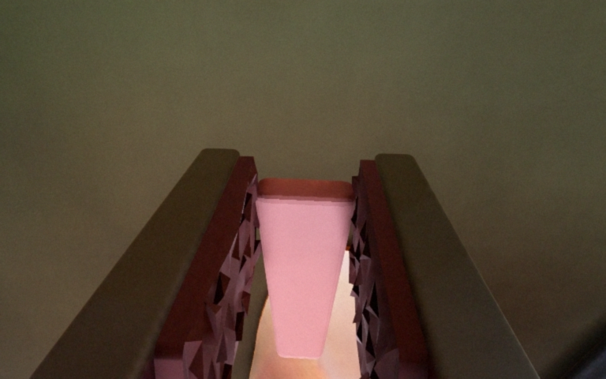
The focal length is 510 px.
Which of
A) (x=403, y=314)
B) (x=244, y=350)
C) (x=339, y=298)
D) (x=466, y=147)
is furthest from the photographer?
(x=244, y=350)

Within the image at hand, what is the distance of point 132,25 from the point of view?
0.371 ft

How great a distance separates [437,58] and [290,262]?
0.217ft

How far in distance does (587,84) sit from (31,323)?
177mm

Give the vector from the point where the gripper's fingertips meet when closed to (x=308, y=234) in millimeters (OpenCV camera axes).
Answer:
(0, 3, -3)

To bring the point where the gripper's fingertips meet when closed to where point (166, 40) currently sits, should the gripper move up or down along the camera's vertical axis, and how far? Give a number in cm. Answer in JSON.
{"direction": "up", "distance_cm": 3.6}

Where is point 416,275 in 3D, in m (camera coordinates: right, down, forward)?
(0.009, 0.007, 0.042)

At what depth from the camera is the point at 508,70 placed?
0.117 metres

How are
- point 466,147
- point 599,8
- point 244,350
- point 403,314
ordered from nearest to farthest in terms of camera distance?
point 403,314, point 599,8, point 466,147, point 244,350

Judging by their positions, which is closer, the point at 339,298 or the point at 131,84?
the point at 131,84

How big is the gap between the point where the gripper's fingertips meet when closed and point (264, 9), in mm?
56

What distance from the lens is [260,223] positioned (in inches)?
2.78

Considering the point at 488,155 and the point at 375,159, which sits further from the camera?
the point at 488,155

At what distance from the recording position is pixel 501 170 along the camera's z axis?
13.3 cm

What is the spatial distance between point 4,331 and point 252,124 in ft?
0.385

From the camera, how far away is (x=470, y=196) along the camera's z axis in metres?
0.138

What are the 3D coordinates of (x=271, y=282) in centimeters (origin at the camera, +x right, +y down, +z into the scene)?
(-0.5, 1.4, 7.6)

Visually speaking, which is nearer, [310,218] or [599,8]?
[310,218]

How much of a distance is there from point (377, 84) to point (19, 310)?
13.5 cm

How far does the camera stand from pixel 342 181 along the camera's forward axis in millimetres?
70

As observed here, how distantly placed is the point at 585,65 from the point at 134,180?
0.373ft

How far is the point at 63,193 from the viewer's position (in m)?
0.140

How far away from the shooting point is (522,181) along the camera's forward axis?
0.443 ft

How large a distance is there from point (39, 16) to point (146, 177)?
1.77 inches

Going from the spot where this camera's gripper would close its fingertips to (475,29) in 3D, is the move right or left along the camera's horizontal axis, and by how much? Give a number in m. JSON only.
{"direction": "right", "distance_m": 0.037}

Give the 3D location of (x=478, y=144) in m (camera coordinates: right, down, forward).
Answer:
(0.044, -0.011, 0.129)

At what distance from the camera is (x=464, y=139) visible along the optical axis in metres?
0.128
